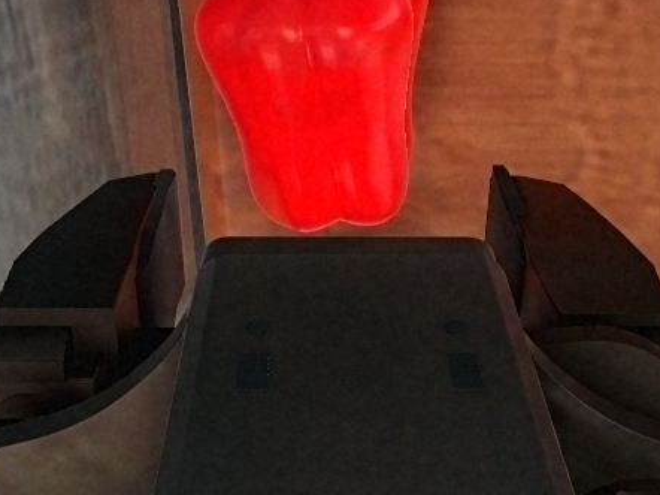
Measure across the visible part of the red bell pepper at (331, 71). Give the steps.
Real size ≈ 4.2 cm
Edge pixels: (201, 57), (411, 81)
Size in pixels = √((411 - 201)² + (81 - 57)²) = 211 px
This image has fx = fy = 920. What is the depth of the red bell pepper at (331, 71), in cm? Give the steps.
Distance = focal length × real size / size in pixels = 920 × 4.2 / 211 = 18.3 cm
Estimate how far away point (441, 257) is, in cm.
8.3
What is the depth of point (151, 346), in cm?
11.8
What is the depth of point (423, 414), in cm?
6.5
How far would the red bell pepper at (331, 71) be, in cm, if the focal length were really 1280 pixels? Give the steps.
Distance = focal length × real size / size in pixels = 1280 × 4.2 / 211 = 25.5 cm
